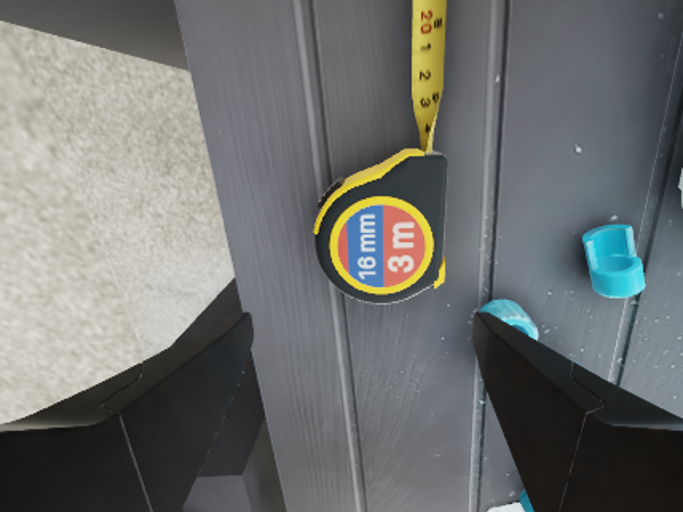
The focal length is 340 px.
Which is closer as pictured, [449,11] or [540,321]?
[449,11]

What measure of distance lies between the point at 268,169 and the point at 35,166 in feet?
3.660

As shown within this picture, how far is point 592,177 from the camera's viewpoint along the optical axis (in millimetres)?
148

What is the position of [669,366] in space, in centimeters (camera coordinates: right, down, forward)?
(19.1, 6.4, 18.0)

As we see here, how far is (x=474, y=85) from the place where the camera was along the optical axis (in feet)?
0.460

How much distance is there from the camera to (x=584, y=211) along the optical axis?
15.4 centimetres

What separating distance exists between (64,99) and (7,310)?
719 millimetres

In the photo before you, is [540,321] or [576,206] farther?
[540,321]

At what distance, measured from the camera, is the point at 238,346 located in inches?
4.11

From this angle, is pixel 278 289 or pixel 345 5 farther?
pixel 278 289

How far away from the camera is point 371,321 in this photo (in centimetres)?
19.0

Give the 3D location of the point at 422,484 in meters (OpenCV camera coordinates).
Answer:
(0.058, 0.155, 0.233)

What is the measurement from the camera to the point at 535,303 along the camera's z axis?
175 millimetres

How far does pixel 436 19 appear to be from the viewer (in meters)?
0.121

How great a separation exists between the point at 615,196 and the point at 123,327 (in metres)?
1.322

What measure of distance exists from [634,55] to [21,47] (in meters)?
1.178

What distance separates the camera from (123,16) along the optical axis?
0.242 metres

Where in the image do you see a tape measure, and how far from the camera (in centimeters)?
[372, 211], 13.2 centimeters
